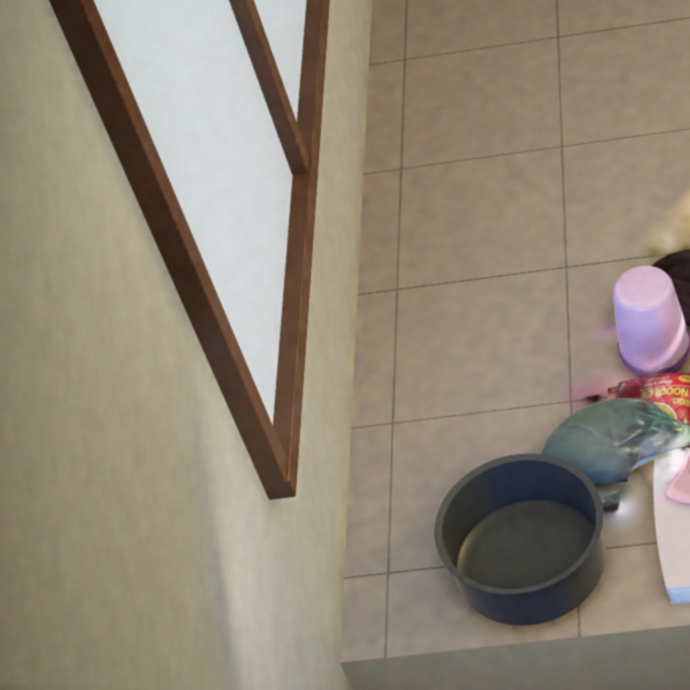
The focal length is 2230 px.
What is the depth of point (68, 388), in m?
2.34
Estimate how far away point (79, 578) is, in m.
2.29
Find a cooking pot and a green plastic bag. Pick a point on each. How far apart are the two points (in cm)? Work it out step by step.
Cooking pot: pixel (510, 567), depth ≈ 346.8 cm
Green plastic bag: pixel (608, 430), depth ≈ 351.8 cm
Difference in the image plane ≈ 26.1 cm
Depth difference = 351.8 - 346.8 = 5.0 cm
Distance = sqrt(difference in the image plane^2 + depth difference^2) = sqrt(26.1^2 + 5.0^2) = 26.6 cm
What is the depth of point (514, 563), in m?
3.47
